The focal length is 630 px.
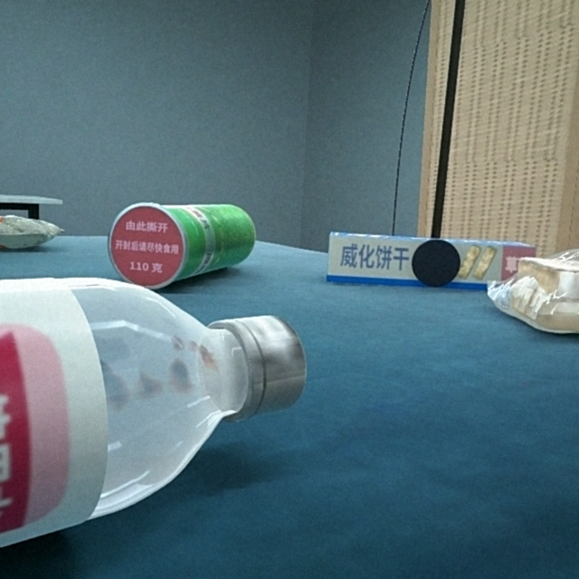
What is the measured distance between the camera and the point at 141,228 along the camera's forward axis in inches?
20.79

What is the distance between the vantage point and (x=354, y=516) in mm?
177

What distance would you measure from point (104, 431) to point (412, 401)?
172 millimetres

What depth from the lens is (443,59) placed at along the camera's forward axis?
1617 millimetres

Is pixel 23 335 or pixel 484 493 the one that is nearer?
pixel 23 335

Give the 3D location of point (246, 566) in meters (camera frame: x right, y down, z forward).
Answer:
(-0.010, 0.066, 0.150)

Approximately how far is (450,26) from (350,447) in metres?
1.591

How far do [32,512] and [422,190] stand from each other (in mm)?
1660

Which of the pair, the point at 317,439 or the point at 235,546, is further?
the point at 317,439

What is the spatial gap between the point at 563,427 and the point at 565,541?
0.096 meters

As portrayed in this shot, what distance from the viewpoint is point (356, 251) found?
0.639 meters

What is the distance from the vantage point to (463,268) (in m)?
0.638

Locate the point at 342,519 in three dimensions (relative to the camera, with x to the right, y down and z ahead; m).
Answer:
(0.015, 0.064, 0.174)

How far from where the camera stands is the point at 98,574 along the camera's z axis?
0.144 meters

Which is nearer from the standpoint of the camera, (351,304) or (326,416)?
(326,416)

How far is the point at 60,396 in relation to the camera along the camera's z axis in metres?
0.132

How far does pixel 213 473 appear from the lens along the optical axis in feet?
0.651
